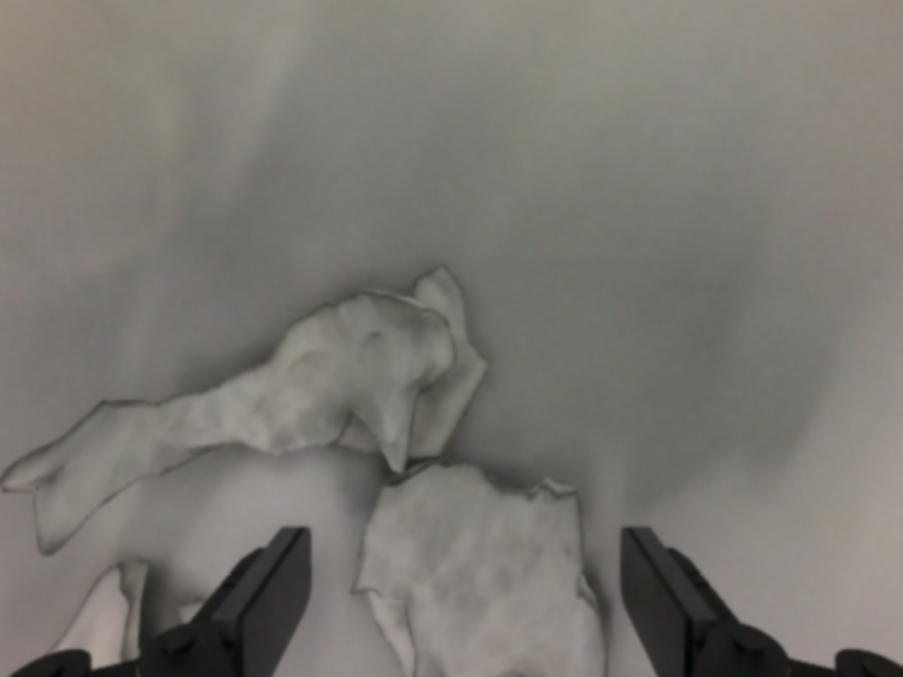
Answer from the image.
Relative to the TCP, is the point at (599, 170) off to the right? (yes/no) Yes
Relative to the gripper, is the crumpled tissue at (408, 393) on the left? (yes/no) Yes
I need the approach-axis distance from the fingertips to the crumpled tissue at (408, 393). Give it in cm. Around 0.6 cm
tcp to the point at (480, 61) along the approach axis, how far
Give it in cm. Around 2.1 cm
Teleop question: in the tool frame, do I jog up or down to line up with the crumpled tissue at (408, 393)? Up
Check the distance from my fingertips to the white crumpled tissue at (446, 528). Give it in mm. Around 11 mm
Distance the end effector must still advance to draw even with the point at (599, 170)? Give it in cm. Around 2.1 cm
